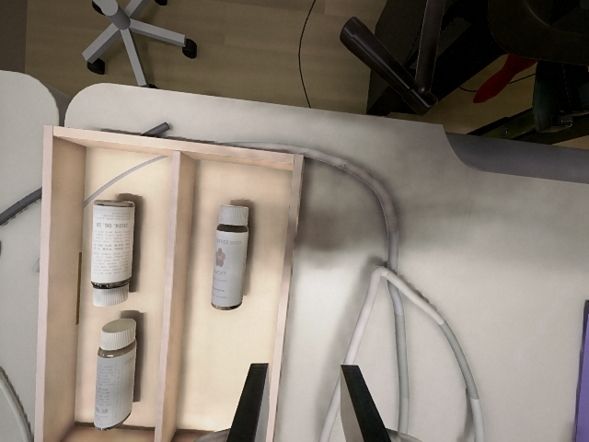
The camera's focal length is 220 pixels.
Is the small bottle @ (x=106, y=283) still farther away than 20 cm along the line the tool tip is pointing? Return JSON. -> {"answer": false}
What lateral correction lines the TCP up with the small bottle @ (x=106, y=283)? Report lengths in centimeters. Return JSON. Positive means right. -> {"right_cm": -14.0}
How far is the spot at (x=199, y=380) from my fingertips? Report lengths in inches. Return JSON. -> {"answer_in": 6.0}
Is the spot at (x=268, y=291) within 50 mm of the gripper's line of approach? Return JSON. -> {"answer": true}
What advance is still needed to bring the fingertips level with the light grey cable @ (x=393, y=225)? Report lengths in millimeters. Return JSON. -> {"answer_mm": 94}
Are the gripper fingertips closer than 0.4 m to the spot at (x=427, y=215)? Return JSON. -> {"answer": true}
